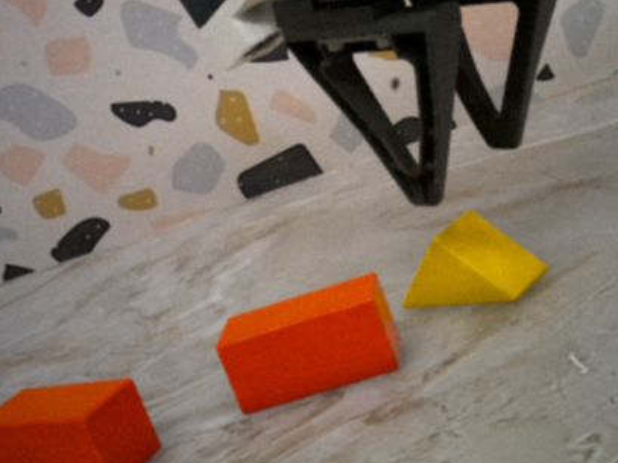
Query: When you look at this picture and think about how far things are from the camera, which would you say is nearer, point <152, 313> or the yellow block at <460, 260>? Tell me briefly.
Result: The yellow block at <460, 260> sits closer.
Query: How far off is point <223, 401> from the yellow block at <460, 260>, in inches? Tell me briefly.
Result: Best guess: 4.1 inches.
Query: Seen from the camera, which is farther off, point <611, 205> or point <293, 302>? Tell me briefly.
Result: Point <611, 205> is the farther one.
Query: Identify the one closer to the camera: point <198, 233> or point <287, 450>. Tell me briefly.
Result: Closer: point <287, 450>
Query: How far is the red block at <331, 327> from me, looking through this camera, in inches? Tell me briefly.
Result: About 15.6 inches.
